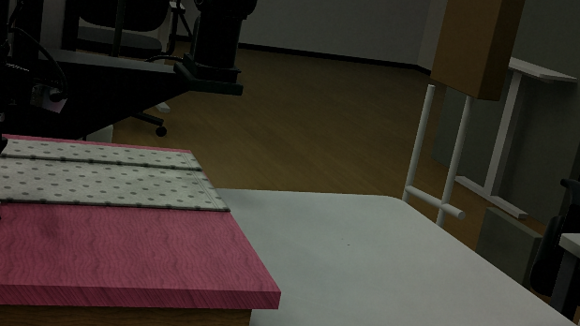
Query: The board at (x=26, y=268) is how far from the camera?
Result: The depth is 76.3 cm.
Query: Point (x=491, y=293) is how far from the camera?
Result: The depth is 111.6 cm.
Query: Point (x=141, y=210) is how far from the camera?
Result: The depth is 96.2 cm.
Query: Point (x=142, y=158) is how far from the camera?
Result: The depth is 112.8 cm.
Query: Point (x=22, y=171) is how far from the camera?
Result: The depth is 100.2 cm.
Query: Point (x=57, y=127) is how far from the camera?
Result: The depth is 142.7 cm.
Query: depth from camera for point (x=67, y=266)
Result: About 78.2 cm.
